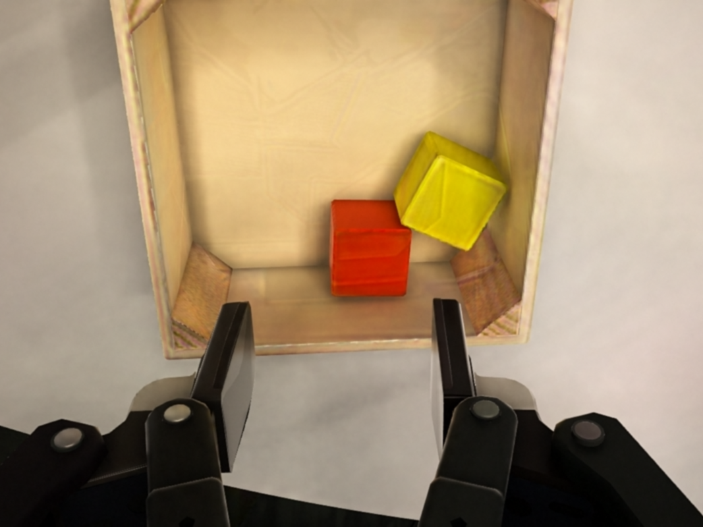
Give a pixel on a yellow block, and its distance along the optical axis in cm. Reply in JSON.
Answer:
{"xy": [443, 194], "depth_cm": 27.4}

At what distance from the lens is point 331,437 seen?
36.9 cm

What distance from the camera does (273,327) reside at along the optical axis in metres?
0.277

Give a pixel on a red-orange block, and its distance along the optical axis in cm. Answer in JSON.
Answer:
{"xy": [372, 261], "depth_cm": 28.5}

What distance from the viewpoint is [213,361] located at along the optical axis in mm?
158

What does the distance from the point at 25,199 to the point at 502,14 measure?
7.73 inches

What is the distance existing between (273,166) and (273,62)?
0.133 ft

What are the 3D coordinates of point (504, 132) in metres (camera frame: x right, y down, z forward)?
(0.057, -0.049, 0.280)

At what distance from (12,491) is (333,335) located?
0.154 meters

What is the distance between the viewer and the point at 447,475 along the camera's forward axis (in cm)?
12.5

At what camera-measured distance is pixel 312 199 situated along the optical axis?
0.303 m

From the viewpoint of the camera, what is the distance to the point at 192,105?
0.924 ft

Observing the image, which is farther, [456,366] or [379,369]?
[379,369]

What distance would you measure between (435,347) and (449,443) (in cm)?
3.7

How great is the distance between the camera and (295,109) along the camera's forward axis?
0.934 ft

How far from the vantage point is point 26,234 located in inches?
12.11

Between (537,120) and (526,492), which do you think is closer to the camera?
(526,492)

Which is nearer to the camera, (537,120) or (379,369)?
(537,120)

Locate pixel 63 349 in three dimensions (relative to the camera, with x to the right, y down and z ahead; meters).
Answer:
(-0.126, 0.038, 0.335)
